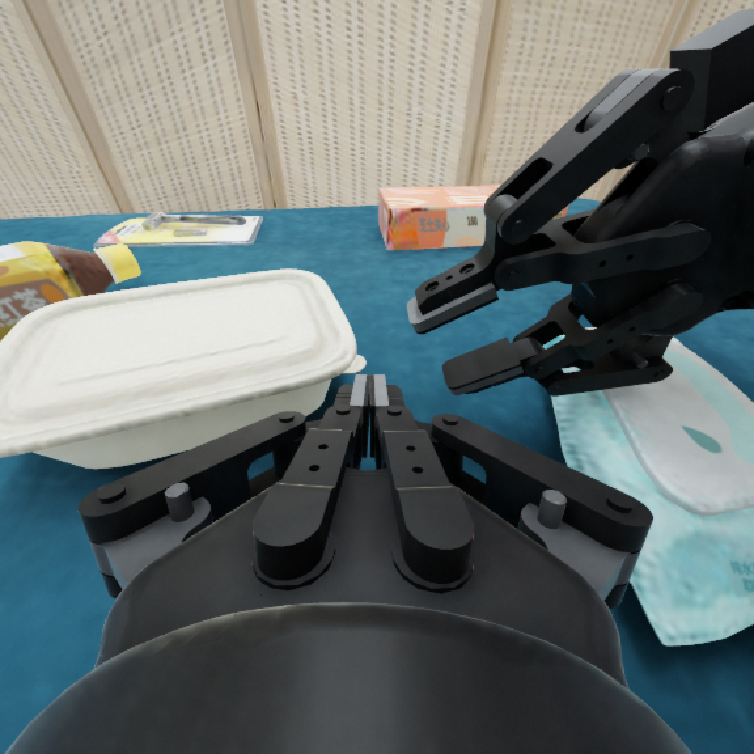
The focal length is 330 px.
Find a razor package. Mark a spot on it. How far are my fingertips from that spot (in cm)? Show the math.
Where the fingertips would meet: at (369, 400), depth ≈ 15.4 cm
Razor package: at (208, 234), depth ≈ 43.9 cm
Forward = object depth - fingertip depth = 43.9 - 15.4 = 28.5 cm
Right of the fingertips ≈ -21.3 cm
Down from the fingertips ≈ -19.7 cm
Straight-line distance = √(forward² + right² + down²) = √(28.5² + (-21.3)² + (-19.7)²) = 40.7 cm
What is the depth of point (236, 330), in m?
0.20
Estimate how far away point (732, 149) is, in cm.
10.5
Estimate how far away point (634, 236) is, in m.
0.12
